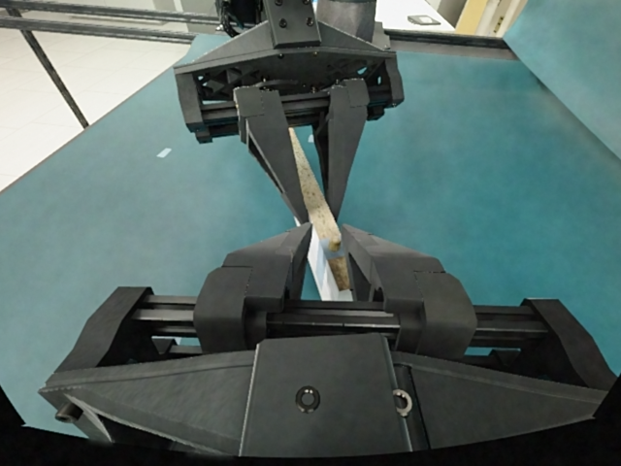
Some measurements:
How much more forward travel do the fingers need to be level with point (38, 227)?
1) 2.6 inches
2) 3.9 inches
1) 2.6 inches

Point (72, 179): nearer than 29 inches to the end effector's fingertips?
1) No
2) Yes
2) Yes

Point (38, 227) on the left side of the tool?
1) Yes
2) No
1) Yes

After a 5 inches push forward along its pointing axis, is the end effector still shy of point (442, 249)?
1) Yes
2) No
2) No

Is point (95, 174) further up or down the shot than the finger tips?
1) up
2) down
1) up

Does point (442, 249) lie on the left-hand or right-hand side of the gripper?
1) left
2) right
2) right

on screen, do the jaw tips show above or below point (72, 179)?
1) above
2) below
2) below

